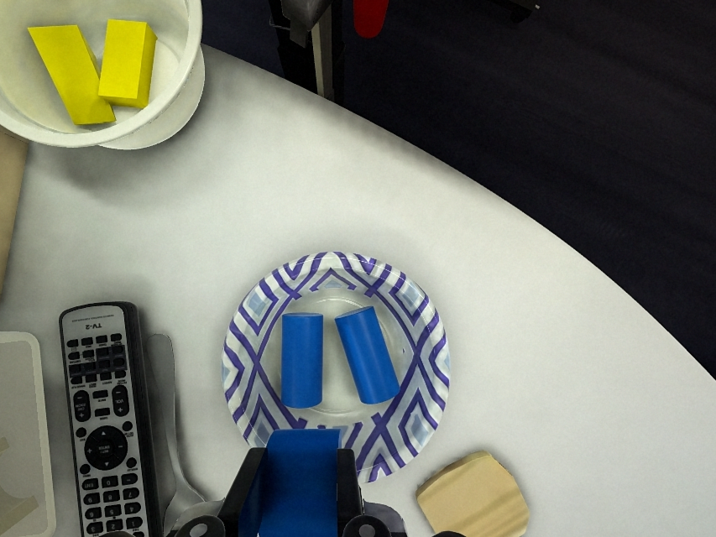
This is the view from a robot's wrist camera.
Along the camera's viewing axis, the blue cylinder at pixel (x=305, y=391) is 199 mm out.
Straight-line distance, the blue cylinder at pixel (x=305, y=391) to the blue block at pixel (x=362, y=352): 45 mm.
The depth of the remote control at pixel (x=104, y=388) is 198 mm.
